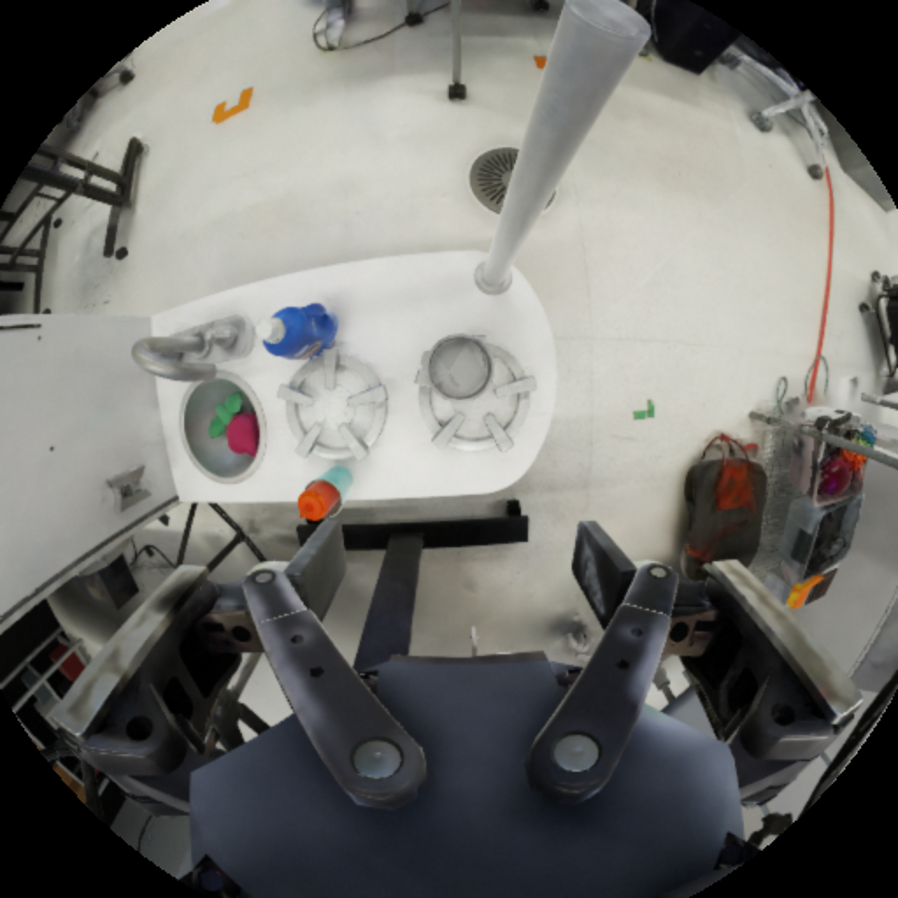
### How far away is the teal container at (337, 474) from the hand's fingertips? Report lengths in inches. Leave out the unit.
11.8

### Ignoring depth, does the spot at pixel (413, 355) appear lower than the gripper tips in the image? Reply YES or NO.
NO

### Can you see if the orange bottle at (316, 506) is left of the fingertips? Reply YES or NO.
YES

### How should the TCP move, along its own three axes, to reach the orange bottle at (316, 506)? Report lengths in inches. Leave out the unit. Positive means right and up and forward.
-5.6, -2.9, +8.0

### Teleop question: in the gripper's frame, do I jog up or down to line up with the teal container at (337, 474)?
down

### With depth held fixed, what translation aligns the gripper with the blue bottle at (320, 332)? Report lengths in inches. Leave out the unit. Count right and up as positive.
-5.6, +4.2

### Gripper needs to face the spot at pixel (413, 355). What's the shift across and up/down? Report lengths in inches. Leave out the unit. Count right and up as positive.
-1.9, +3.2

